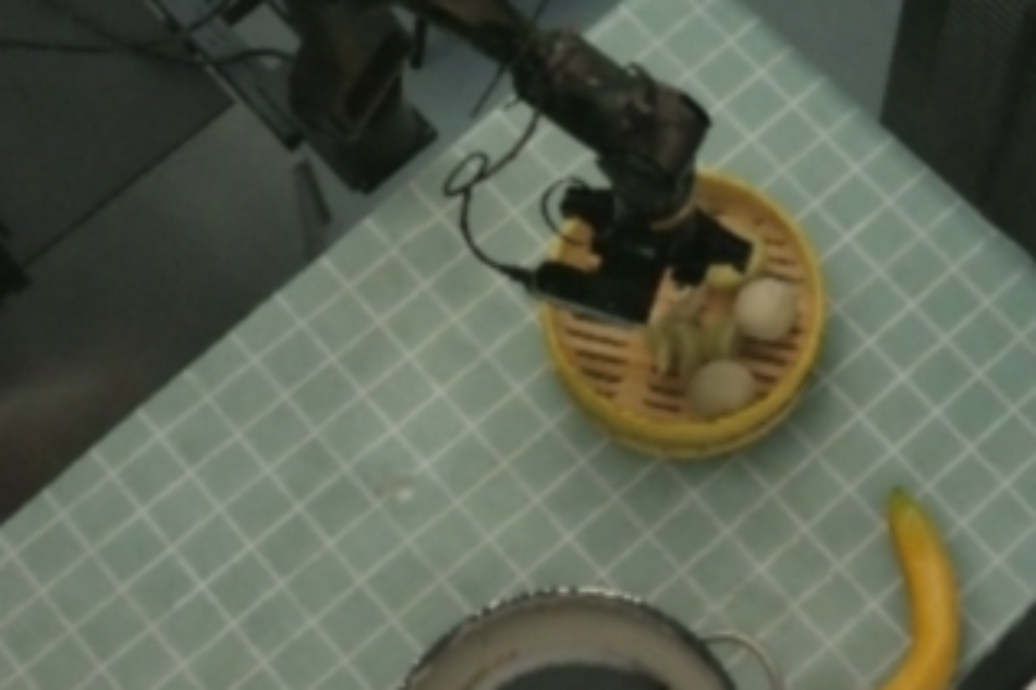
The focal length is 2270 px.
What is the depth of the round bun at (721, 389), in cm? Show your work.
Physical size ≈ 5.1 cm
Edges: (689, 400), (752, 379)
Size in the image = √((752 − 689)² + (400 − 379)²) = 66 px
Depth = focal length × physical size / size in the image = 2270 × 5.1 / 66 = 175.4 cm
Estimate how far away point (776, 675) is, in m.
1.624
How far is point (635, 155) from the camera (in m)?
1.484
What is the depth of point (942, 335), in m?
1.806
